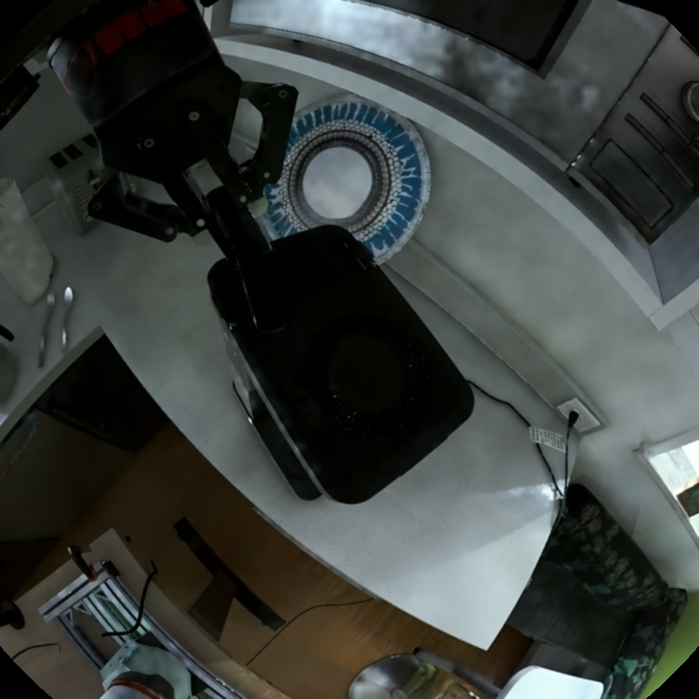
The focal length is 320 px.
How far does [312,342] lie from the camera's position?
27.1cm

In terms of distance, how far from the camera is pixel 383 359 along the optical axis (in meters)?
0.28

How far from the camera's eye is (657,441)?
55.0cm

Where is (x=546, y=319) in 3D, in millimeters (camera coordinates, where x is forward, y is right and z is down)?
(627, 453, -70)

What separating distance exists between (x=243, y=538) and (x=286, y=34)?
1.56 metres

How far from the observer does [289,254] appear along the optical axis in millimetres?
306

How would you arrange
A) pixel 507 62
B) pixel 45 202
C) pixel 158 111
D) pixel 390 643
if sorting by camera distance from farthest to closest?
pixel 390 643 > pixel 45 202 > pixel 507 62 > pixel 158 111

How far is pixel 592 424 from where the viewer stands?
2.186 ft

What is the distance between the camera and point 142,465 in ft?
3.88

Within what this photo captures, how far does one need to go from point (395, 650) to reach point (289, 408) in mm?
1653

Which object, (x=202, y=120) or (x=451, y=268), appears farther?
(x=451, y=268)

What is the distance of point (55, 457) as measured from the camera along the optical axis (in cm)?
60.6

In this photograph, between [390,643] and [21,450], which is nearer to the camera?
[21,450]

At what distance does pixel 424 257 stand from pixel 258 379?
0.59 metres

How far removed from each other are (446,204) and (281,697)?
115.8 cm

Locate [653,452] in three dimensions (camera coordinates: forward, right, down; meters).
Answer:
(0.568, 0.865, 0.294)

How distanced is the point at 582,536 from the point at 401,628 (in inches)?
37.85

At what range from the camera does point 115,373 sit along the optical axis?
70.8 cm

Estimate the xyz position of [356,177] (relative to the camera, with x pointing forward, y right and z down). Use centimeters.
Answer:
(61.5, 1.5, -37.4)

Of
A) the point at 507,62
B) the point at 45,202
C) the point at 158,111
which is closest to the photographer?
the point at 158,111

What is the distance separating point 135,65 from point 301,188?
26.15 inches

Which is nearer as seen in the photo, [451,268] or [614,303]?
[614,303]

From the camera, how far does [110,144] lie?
102 millimetres
